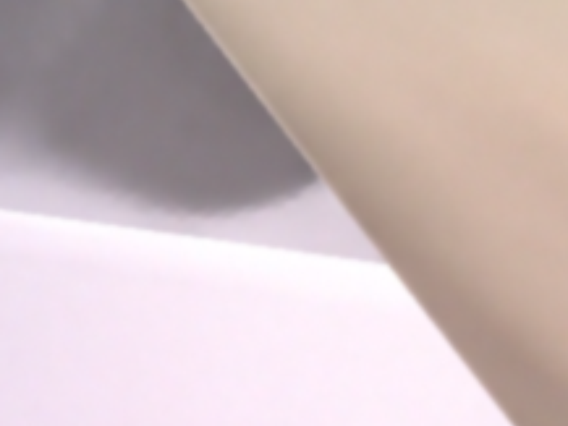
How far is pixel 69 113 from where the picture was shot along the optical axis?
0.753 metres

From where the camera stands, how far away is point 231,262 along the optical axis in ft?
1.704

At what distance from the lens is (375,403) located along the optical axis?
484mm

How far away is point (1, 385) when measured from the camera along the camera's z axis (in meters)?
0.527

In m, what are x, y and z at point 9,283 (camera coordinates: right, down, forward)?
(-0.051, 0.013, 0.542)

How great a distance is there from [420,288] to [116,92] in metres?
0.446

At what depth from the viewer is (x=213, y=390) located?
1.648 feet

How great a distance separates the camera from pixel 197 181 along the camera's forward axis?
0.715 meters

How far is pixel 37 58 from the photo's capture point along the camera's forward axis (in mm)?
773

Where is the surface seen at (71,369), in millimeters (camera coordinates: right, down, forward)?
(-38, 28, 521)

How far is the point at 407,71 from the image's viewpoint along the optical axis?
0.858 feet

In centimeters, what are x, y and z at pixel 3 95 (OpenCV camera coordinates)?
(-7.4, -3.1, 76.9)

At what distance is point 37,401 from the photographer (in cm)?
52.1
